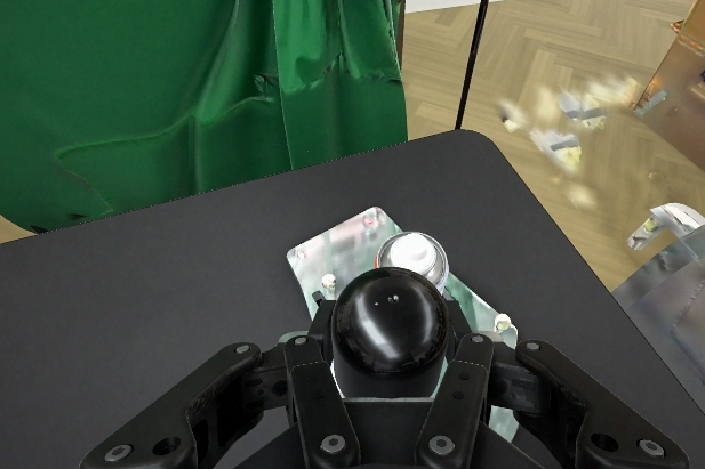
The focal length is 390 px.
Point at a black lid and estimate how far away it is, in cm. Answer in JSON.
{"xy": [394, 305], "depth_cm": 15.8}
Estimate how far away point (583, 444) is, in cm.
9.3
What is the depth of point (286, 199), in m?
0.51
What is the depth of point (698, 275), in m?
0.58
